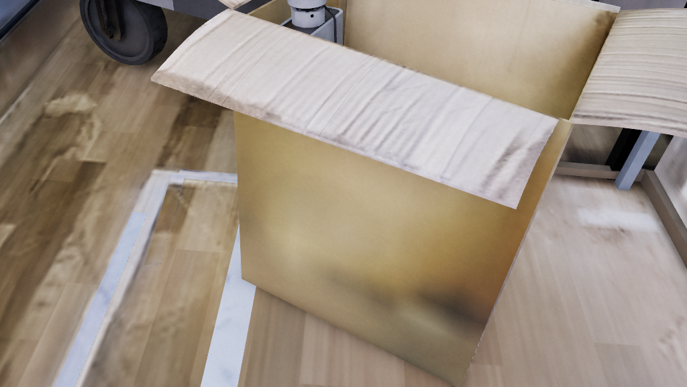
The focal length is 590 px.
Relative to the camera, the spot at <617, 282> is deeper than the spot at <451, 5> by 17.3 cm.
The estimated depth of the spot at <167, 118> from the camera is 106.6 cm.
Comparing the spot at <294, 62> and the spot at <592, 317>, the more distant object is the spot at <592, 317>.
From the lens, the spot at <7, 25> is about 104.7 cm away.
